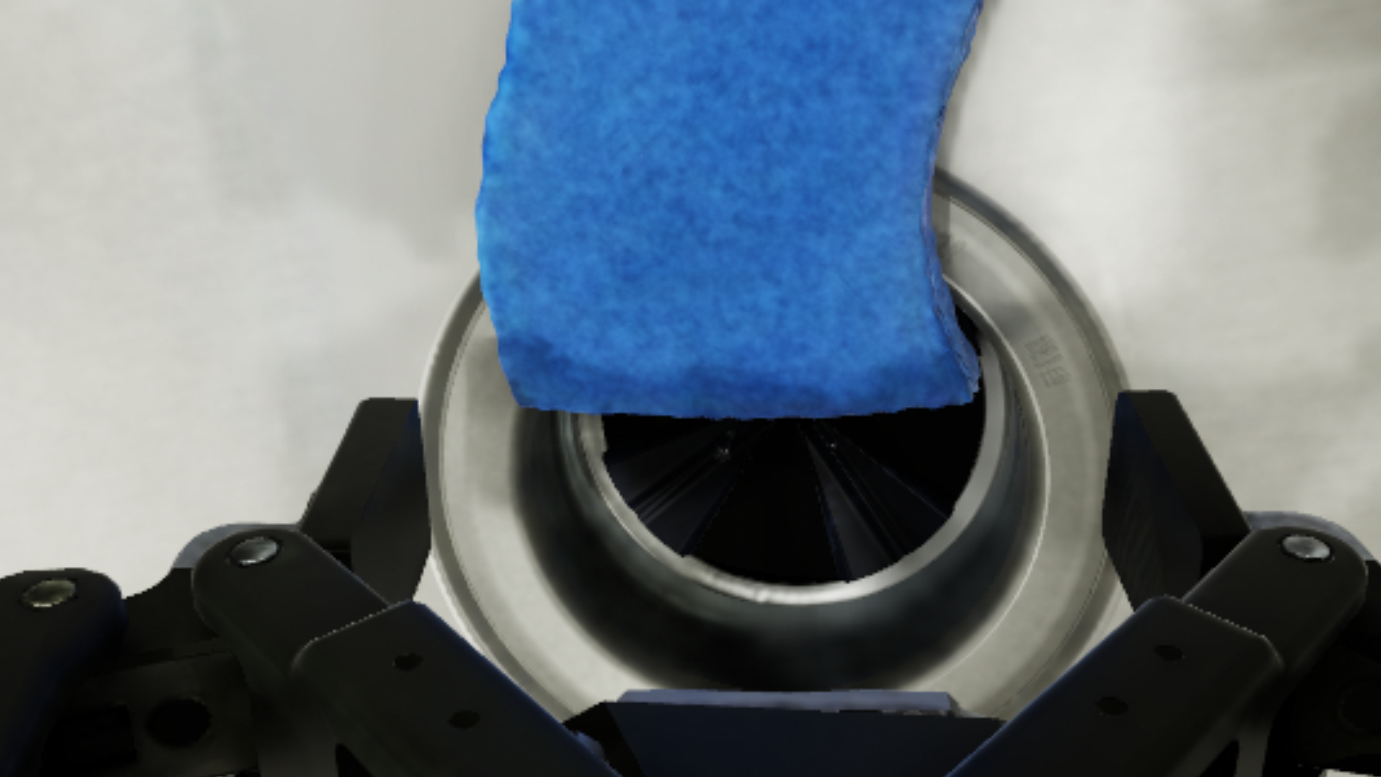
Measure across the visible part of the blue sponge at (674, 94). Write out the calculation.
True size ≈ 6.0 cm
Opposite edges: (498, 79), (944, 117)
Size in pixels = sqrt((944 - 498)^2 + (117 - 79)^2) = 448 px
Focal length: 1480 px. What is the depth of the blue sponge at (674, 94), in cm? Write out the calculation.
Distance = focal length * true size / size in pixels = 1480 * 6.0 / 448 = 19.8 cm
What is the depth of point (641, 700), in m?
0.128
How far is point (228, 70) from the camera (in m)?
0.230
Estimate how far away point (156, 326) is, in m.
0.246
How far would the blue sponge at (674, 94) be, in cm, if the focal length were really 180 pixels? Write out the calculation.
Distance = focal length * true size / size in pixels = 180 * 6.0 / 448 = 2.4 cm
